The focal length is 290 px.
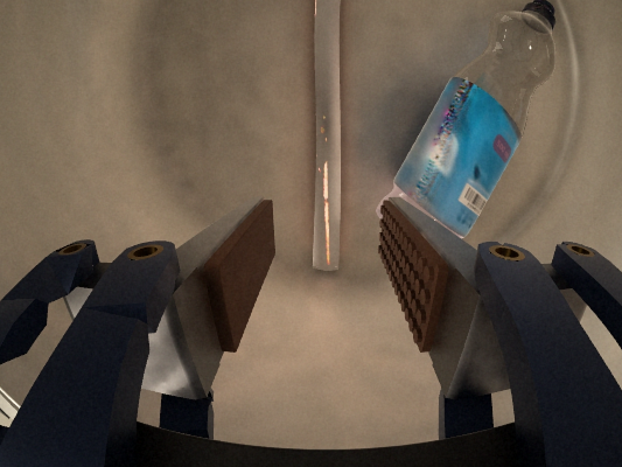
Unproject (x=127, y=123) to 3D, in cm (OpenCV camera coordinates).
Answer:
(-13.3, -7.9, 17.1)

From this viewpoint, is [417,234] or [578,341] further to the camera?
[417,234]

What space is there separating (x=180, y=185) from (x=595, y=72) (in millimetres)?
366

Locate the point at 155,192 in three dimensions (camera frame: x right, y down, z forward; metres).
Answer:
(-0.116, -0.031, 0.193)

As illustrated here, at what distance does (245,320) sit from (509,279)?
54 millimetres

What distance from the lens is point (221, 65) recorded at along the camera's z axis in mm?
178

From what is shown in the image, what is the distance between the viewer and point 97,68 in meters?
0.13

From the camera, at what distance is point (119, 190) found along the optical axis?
158 mm

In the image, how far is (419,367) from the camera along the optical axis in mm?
178

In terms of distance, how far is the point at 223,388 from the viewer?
14.2cm

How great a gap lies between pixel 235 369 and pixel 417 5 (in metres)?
0.27

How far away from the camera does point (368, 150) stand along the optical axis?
0.20 metres

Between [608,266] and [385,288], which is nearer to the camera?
[608,266]

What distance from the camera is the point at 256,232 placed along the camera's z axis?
0.247 feet

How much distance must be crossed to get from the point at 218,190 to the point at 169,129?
0.212 ft

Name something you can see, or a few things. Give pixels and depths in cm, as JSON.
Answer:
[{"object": "clear blue-labelled bottle", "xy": [476, 159], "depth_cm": 14.6}, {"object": "metal ladle", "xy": [329, 77], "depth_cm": 16.8}]

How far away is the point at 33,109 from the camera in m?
0.09

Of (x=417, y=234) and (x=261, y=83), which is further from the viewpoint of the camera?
(x=261, y=83)
